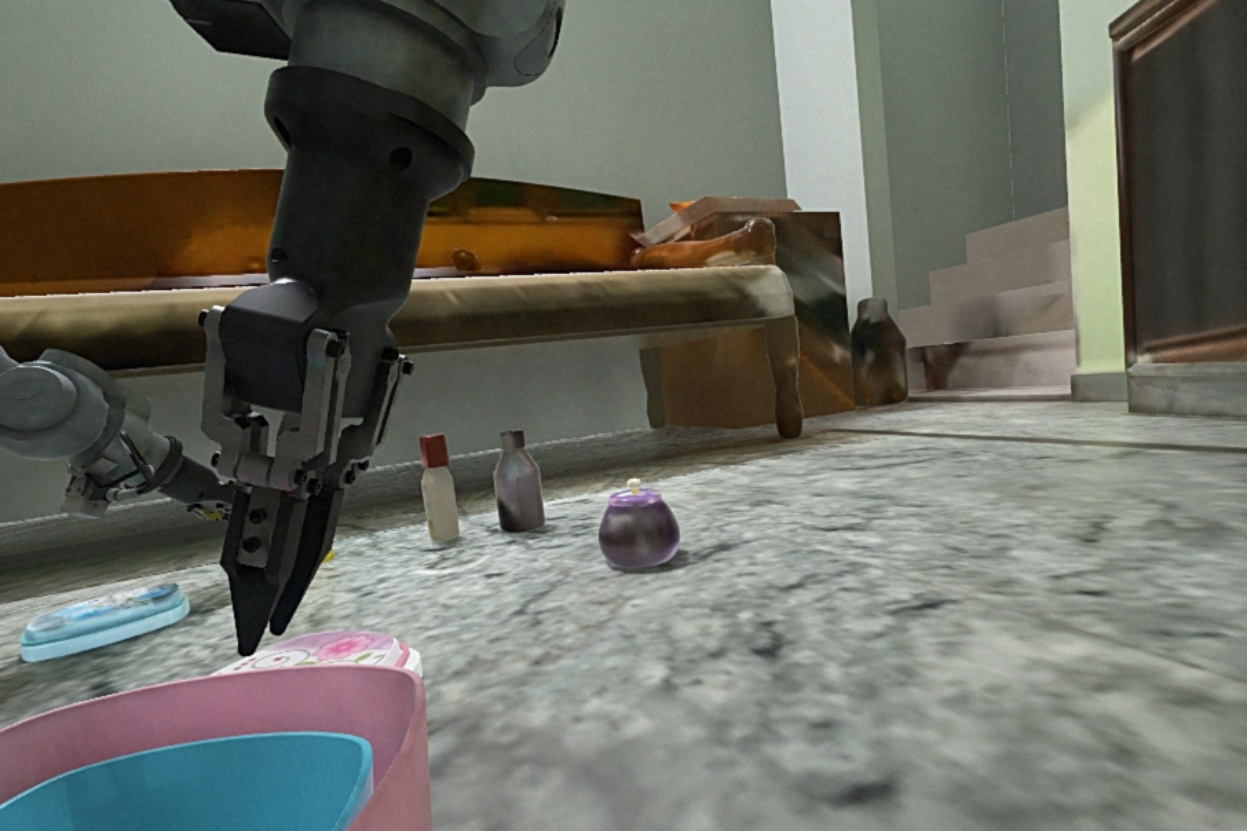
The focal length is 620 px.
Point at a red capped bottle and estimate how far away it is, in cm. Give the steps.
Pixel: (443, 529)
Edge pixels: (435, 467), (444, 540)
Size in pixels = √((444 − 435)² + (540 − 467)²) = 74 px
Actual size ≈ 10.4 cm
Depth = focal length × actual size / size in pixels = 620 × 10.4 / 74 = 87.1 cm
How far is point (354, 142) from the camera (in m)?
0.20
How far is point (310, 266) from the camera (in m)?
0.21
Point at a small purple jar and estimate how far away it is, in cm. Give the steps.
Pixel: (622, 544)
Edge pixels: (598, 539), (679, 530)
Size in pixels = √((679 − 598)² + (539 − 530)²) = 81 px
Actual size ≈ 8.9 cm
Depth = focal length × actual size / size in pixels = 620 × 8.9 / 81 = 68.1 cm
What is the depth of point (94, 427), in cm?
61.9
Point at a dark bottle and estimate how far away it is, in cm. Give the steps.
Pixel: (512, 508)
Edge pixels: (513, 448), (523, 532)
Size in pixels = √((523 − 513)² + (532 − 448)²) = 85 px
Actual size ≈ 11.9 cm
Depth = focal length × actual size / size in pixels = 620 × 11.9 / 85 = 86.8 cm
